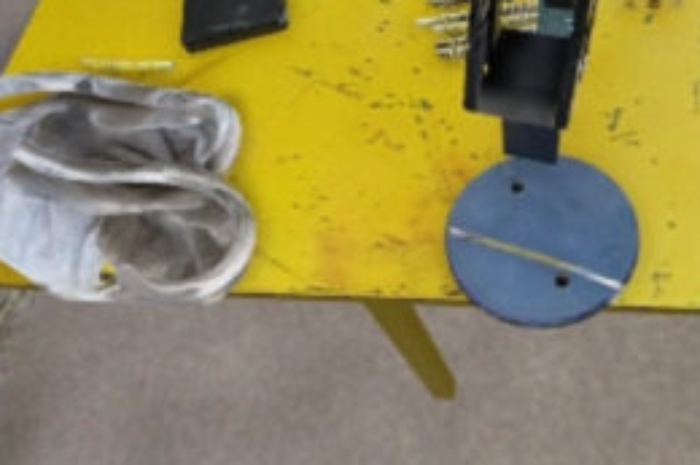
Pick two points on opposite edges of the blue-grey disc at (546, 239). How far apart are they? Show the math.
True size ≈ 8.7 cm
Endpoints: (444, 239), (637, 239)
Size in pixels = 637 - 444 = 193 px
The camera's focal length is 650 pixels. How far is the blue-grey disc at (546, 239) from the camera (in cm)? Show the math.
Distance from the camera = focal length × true size / size in pixels = 650 × 8.7 / 193 = 29.3 cm
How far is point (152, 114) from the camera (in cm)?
39.3
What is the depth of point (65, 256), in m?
0.344
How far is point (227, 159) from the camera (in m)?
0.356
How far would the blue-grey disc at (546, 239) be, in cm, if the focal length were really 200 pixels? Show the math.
Distance from the camera = focal length × true size / size in pixels = 200 × 8.7 / 193 = 9.0 cm
